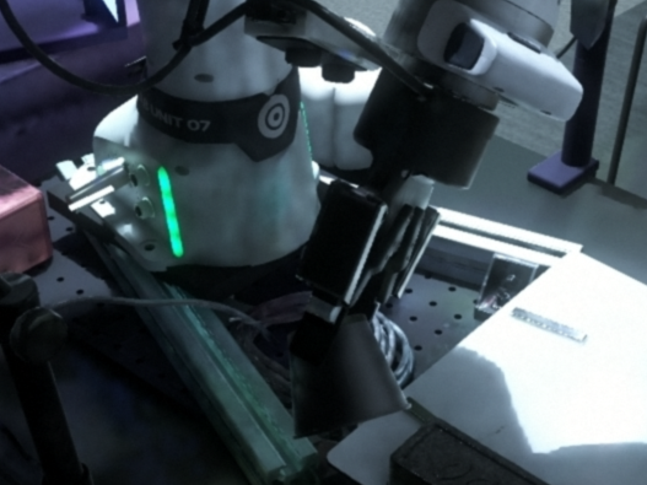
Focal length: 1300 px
1. What is the depth value of the dark cup located at (361, 361) (millimeters)?
741 millimetres
2. Estimate the camera's range to the spot at (44, 297). Measure in millimeters.
1067 millimetres
3. From this vantage point, how far off is the spot at (276, 247) (millimeters)?
1020 millimetres
4. The white board located at (585, 372) to the dark cup located at (361, 361), how far (millimeters)?
242 millimetres
